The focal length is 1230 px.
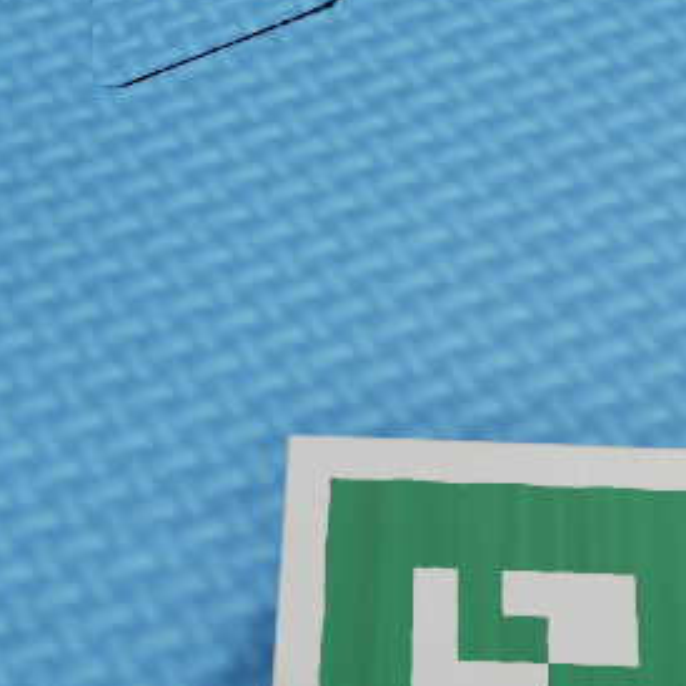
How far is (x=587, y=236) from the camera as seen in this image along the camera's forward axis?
0.443ft

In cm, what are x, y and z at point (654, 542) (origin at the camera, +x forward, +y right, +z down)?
(8.3, 2.1, 1.3)

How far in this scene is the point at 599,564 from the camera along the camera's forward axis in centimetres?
8.3

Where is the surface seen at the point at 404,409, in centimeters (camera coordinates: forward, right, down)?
(12.9, 0.6, 0.7)

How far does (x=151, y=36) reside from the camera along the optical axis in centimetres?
15.1

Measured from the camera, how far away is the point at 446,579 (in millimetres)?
83

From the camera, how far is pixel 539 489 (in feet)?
0.278

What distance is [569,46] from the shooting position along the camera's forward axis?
145mm

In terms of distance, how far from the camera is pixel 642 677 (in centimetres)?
8.0

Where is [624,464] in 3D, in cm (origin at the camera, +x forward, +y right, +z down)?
(8.5, 2.0, 0.8)

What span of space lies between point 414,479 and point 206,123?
0.073m

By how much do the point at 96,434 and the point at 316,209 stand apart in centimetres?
3.5

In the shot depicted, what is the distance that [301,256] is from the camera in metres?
0.137

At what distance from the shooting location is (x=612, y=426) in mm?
126
